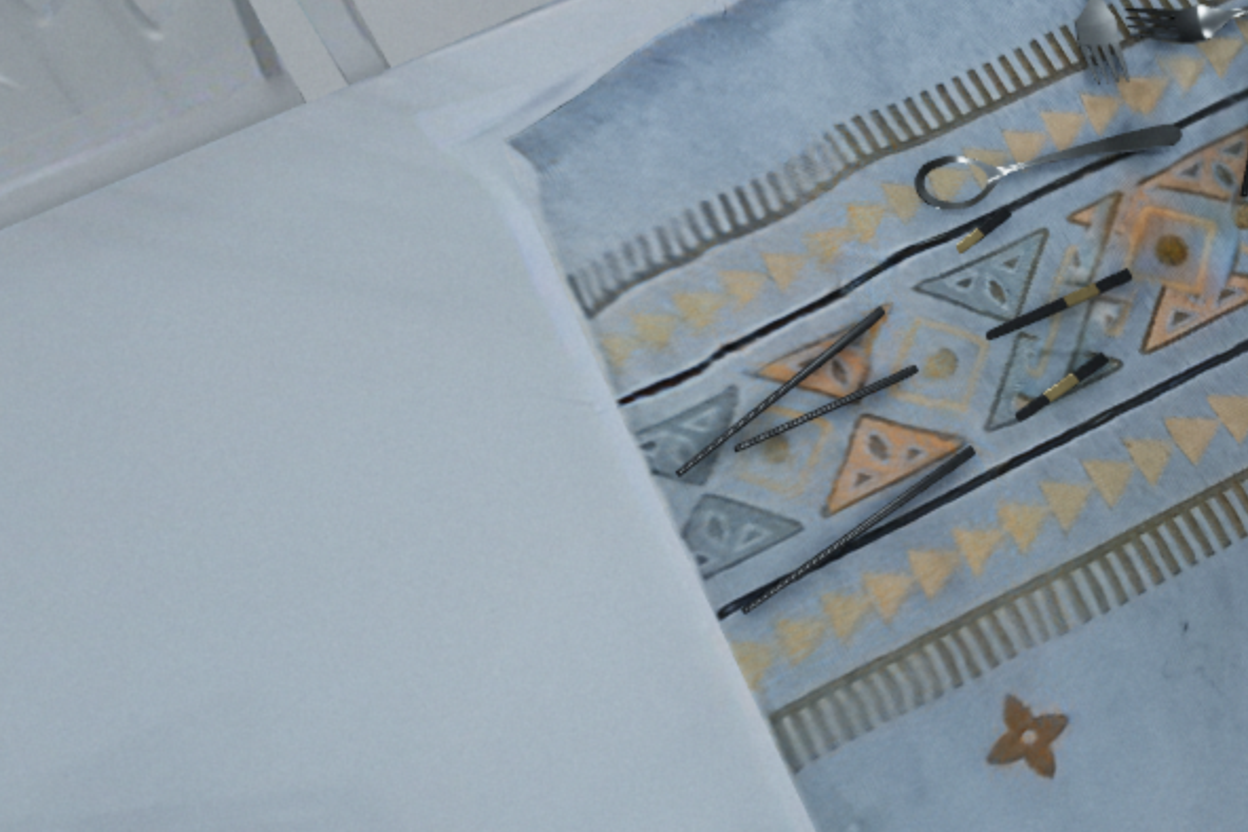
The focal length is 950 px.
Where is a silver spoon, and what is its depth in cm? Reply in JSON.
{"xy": [1160, 140], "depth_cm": 55.0}
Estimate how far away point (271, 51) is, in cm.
64.2
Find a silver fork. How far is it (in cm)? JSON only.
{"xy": [1206, 24], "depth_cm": 56.5}
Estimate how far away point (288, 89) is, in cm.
66.3
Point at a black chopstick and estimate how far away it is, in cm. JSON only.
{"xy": [805, 566], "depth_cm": 50.1}
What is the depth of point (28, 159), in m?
0.629
